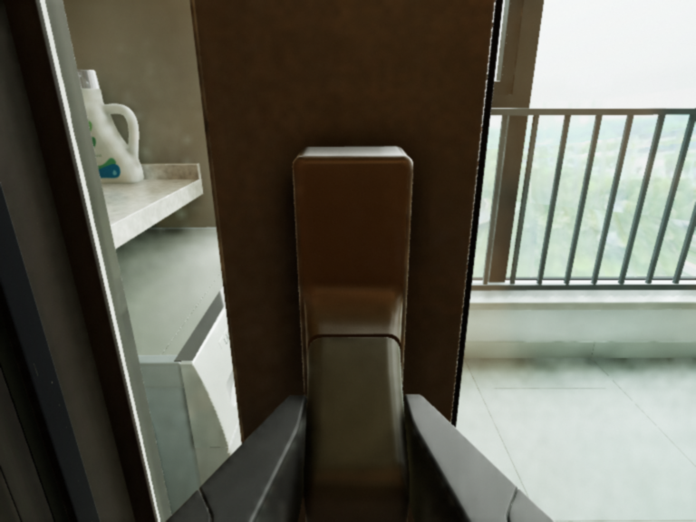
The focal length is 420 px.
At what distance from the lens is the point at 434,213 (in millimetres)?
126

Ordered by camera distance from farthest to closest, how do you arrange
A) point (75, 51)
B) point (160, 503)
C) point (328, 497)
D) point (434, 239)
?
point (75, 51)
point (160, 503)
point (434, 239)
point (328, 497)

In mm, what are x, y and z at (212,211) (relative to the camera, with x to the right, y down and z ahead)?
(-359, -131, 1111)

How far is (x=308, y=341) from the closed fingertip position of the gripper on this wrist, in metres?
0.02

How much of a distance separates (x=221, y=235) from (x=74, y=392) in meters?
0.18

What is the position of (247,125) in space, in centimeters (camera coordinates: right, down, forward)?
(-2.8, -3.8, 11.7)

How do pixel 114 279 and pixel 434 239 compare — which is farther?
pixel 114 279

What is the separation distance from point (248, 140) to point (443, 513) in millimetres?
100

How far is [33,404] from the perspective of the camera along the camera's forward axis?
0.20m

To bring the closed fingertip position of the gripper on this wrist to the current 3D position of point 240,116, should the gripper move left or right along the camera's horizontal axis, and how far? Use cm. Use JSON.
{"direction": "left", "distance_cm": 2.9}

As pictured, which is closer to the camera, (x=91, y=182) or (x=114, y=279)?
(x=91, y=182)

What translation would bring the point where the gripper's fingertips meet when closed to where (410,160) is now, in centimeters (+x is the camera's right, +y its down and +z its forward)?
(1.6, -6.0, 0.5)

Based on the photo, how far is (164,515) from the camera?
1.359 feet

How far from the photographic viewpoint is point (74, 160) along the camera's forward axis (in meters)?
0.21

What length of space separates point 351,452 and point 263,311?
66 mm

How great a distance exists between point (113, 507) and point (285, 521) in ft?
0.89

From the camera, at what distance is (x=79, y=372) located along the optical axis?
0.24 metres

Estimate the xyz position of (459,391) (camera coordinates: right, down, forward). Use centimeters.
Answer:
(4.1, 4.8, 15.4)

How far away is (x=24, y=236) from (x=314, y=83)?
6.75 inches

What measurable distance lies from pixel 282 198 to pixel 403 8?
0.06 metres

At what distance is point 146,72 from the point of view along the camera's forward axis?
991 millimetres

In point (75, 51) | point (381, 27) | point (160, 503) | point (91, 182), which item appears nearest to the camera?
point (381, 27)

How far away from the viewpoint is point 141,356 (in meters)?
0.51

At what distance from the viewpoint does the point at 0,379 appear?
7.17 inches

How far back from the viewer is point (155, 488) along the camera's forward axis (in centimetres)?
39.5

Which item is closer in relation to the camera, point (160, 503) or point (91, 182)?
point (91, 182)

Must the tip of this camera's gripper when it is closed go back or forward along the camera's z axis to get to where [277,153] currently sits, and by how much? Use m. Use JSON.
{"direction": "forward", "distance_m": 0.022}
